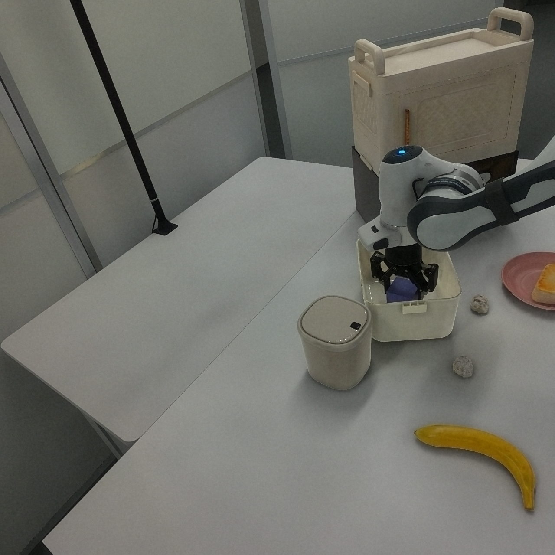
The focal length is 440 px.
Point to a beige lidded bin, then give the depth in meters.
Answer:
[327, 350], 0.799 meters

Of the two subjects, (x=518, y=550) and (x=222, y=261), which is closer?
(x=518, y=550)

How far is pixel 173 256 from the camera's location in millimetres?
1376

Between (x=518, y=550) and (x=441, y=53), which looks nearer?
(x=518, y=550)

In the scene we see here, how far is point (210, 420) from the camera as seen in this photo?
2.876 ft

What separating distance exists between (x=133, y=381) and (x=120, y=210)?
656 mm

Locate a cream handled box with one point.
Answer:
(473, 122)

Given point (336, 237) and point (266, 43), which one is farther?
point (266, 43)

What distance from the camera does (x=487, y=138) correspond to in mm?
1041

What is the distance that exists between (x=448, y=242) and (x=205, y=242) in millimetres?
869

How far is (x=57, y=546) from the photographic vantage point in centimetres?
73.6

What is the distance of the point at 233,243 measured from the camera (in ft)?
4.487

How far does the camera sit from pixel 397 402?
0.834 metres

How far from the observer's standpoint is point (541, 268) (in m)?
1.037

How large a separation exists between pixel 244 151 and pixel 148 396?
4.058ft

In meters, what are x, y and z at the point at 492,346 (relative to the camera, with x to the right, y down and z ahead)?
(0.439, 0.141, 0.895)

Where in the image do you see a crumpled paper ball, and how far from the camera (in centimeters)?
(464, 368), 84.2 centimeters

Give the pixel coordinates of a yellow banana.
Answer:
(508, 452)

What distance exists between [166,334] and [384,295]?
548mm

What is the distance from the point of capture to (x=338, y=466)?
75.8cm

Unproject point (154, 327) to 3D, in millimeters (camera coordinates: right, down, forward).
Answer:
(-316, 129, 1126)
